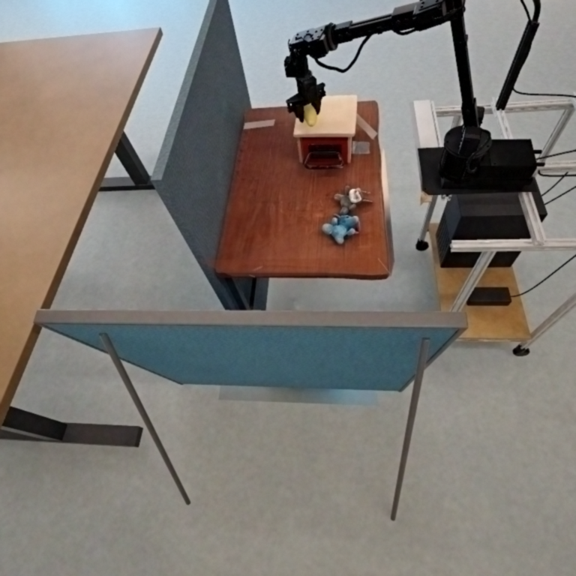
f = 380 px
Between the drawer at [328, 154] and the spot at pixel [435, 240], the one lying at greater depth is the spot at pixel [435, 240].
Comparing how far the spot at pixel [76, 209] and the blue elephant plush toy at [344, 221] are from the camera, the farther is the spot at pixel [76, 209].
In camera coordinates, the spot at pixel [472, 177] has a depth of 0.892 m.
Relative to the camera, the spot at pixel [67, 249] sits at a depth of 0.983 m.
In this image, the depth of the spot at pixel [115, 182] is roughly 2.112 m.
Between the spot at pixel [451, 339] and the spot at pixel [114, 350], the more distant from the lens is the spot at pixel [114, 350].
